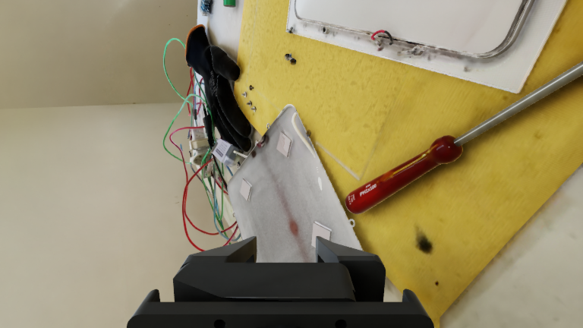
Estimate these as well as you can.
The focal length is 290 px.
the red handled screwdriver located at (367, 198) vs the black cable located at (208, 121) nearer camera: The red handled screwdriver.
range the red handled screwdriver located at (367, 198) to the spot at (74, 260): 61.4 cm.
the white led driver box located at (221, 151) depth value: 43.8 cm.
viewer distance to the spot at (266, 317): 9.5 cm.
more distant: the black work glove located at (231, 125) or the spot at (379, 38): The black work glove located at (231, 125).
